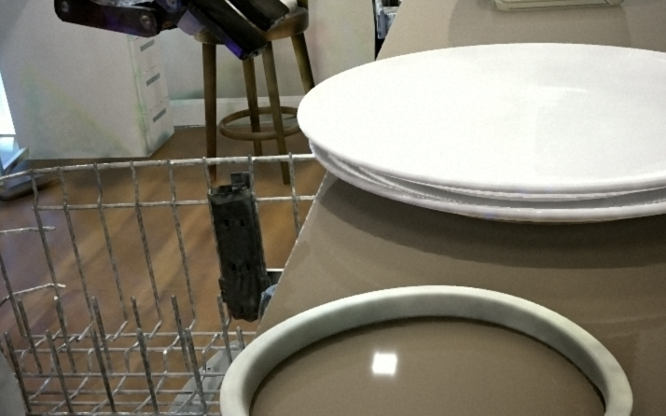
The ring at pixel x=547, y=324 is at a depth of 21.2 centimeters.
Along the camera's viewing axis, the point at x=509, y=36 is 58.4 centimeters out.
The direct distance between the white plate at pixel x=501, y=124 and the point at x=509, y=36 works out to 26.6 centimeters.
